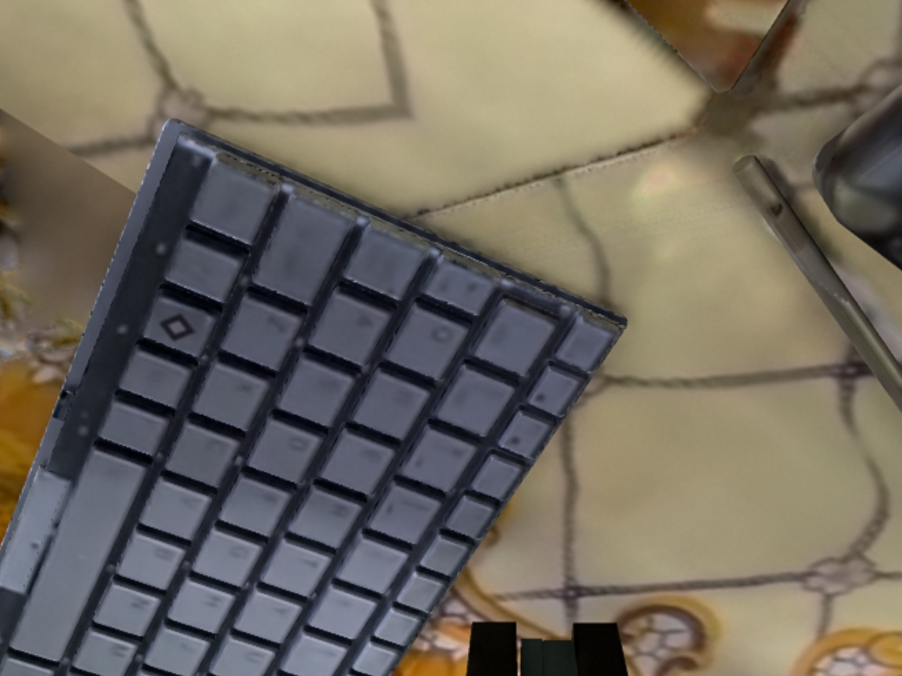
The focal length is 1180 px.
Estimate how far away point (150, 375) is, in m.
0.27
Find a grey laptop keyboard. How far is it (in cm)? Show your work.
Position in the image: (351, 459)
Endpoints: (36, 472), (411, 643)
Size in the image = sqrt((411 - 36)^2 + (643 - 472)^2) = 412 px
Actual size: about 10.6 cm
Depth = focal length * actual size / size in the image = 1180 * 10.6 / 412 = 30.4 cm
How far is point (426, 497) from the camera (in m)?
0.29
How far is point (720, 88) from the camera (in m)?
0.23
